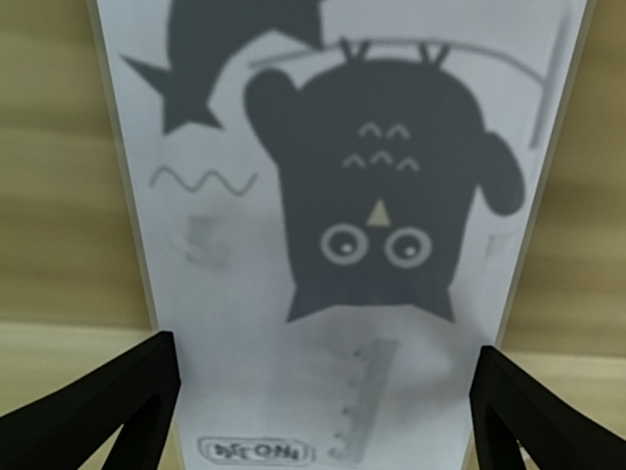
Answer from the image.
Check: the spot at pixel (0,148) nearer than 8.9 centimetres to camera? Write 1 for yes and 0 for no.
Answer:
0
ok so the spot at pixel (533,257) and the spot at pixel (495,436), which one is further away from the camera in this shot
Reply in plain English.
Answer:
The spot at pixel (533,257) is deeper.
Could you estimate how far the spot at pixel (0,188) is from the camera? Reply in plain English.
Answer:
Approximately 12.9 centimetres.
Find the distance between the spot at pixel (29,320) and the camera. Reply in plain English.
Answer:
Around 14.9 centimetres.
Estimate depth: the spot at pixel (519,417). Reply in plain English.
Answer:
Approximately 8.3 centimetres.
